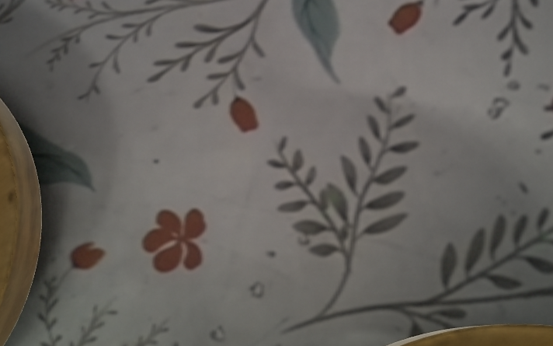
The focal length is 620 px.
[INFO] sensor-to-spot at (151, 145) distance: 6.4 inches
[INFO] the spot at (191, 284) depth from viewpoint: 6.0 inches
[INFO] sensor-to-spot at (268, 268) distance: 6.0 inches
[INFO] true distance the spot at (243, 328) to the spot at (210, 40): 3.0 inches
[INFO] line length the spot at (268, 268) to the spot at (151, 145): 1.8 inches
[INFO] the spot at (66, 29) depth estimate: 6.7 inches
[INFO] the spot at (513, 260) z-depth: 5.8 inches
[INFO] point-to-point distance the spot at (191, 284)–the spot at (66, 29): 3.1 inches
